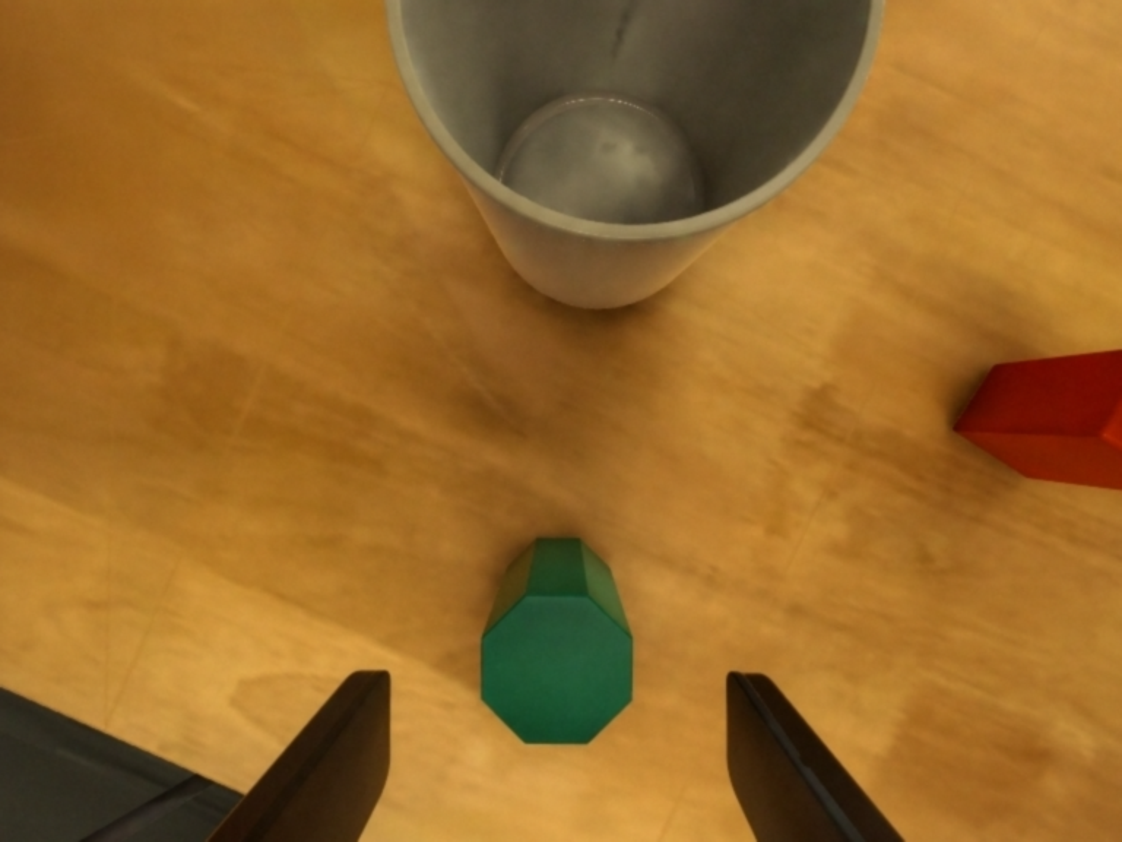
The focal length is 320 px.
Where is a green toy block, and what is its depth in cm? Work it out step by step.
Position in the image: (571, 604)
Opposite edges: (481, 641), (632, 641)
Size in the image = 632 - 481 = 151 px
Actual size ≈ 3.7 cm
Distance from the camera = focal length × actual size / size in the image = 320 × 3.7 / 151 = 7.8 cm
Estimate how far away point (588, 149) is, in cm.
11.3
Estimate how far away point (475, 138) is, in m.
0.093
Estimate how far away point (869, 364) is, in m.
0.116
